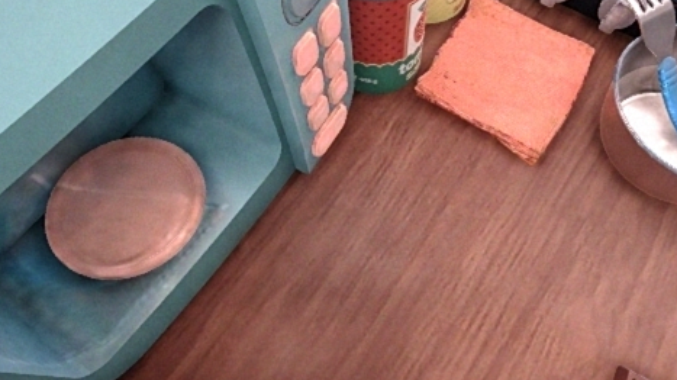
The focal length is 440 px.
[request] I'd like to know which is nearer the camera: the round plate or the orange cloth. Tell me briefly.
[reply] Going with the round plate.
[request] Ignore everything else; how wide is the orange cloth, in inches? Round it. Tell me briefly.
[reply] Around 4 inches, I'd say.
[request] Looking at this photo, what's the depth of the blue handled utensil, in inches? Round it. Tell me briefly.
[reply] Looks like 11 inches.
